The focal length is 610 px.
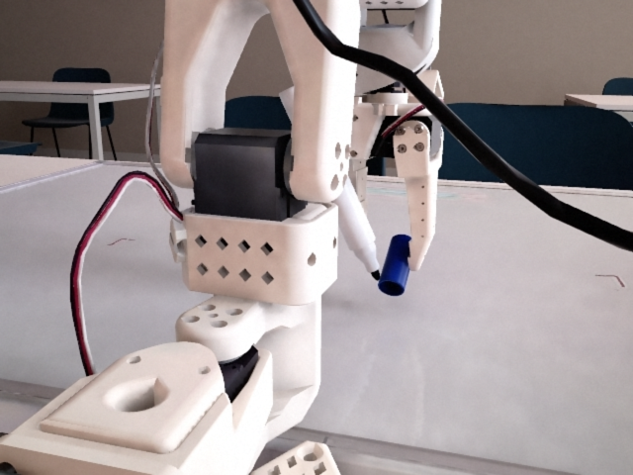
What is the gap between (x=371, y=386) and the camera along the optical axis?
0.294 m

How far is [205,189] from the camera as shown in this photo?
20.3cm

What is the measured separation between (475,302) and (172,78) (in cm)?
26.5

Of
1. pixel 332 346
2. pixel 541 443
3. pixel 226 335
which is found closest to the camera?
pixel 226 335

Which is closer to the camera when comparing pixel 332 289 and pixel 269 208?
pixel 269 208

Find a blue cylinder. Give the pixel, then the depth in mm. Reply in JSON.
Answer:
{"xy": [396, 269], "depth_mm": 369}

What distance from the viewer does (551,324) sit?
1.201ft

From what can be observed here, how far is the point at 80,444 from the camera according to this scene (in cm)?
13.6

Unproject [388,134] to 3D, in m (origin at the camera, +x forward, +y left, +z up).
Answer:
(0.337, -0.040, 0.057)

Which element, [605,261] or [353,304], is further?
[605,261]

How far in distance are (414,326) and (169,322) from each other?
0.146m

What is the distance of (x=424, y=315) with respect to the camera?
37.7 cm

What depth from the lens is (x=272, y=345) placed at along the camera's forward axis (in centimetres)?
22.3

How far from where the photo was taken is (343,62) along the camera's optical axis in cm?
18.8

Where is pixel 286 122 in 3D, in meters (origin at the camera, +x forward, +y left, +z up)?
(1.419, 0.070, 0.268)

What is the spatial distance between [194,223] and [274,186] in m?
0.032

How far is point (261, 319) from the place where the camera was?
0.665 feet
